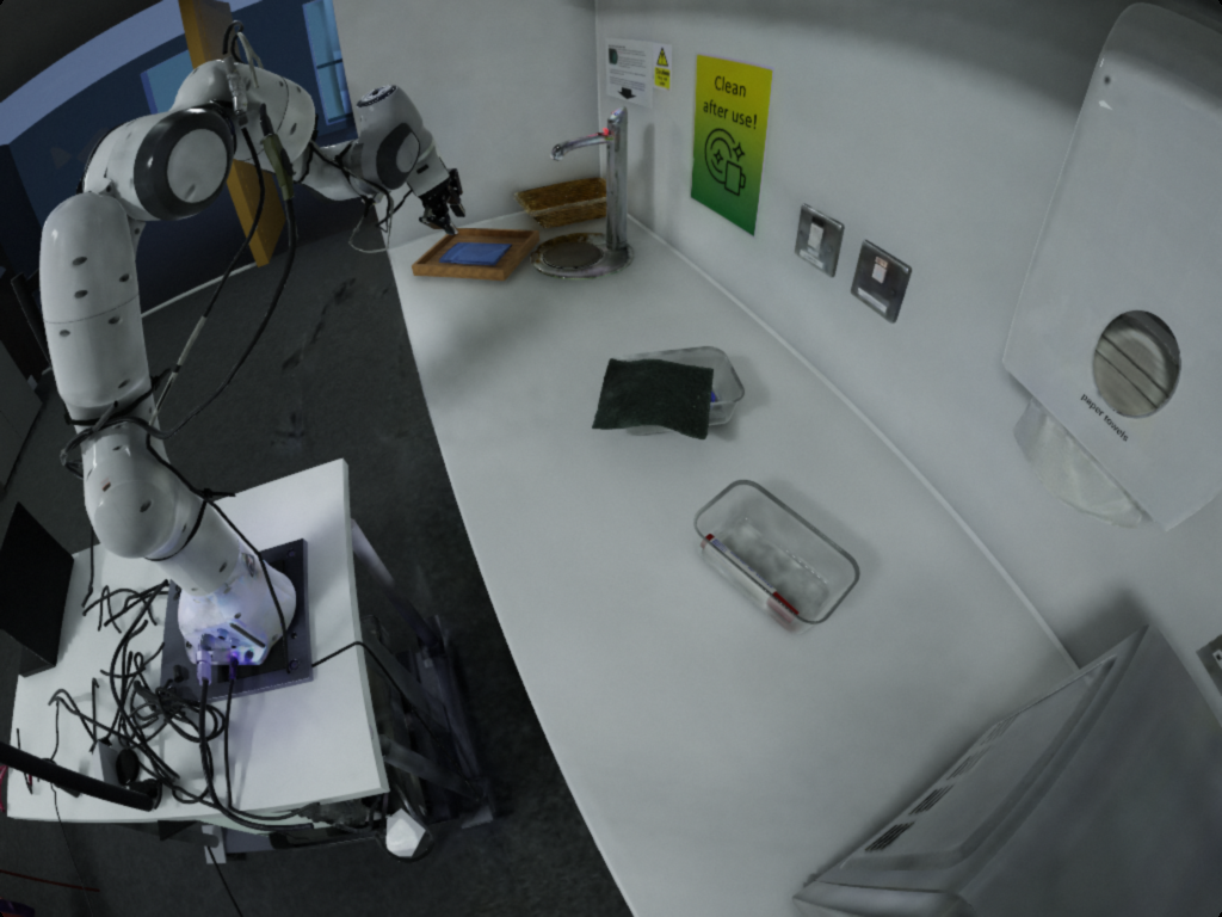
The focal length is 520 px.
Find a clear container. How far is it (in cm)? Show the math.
Location: (772, 528)
Opposite edges: (740, 591), (803, 517)
Apparent size = √((803 - 740)² + (591 - 517)²) = 97 px
Real size ≈ 10.5 cm
Distance = focal length · real size / apparent size = 520 · 10.5 / 97 = 56.3 cm
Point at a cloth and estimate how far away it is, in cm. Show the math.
Location: (658, 388)
Opposite edges: (600, 391), (710, 402)
Apparent size = √((710 - 600)² + (402 - 391)²) = 111 px
Real size ≈ 14.2 cm
Distance = focal length · real size / apparent size = 520 · 14.2 / 111 = 66.5 cm
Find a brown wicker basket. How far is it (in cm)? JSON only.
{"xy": [591, 194], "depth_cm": 125.3}
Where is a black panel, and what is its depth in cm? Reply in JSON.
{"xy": [42, 582], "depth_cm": 57.8}
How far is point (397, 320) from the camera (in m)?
2.53
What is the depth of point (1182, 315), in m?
0.18
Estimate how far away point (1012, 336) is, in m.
0.34
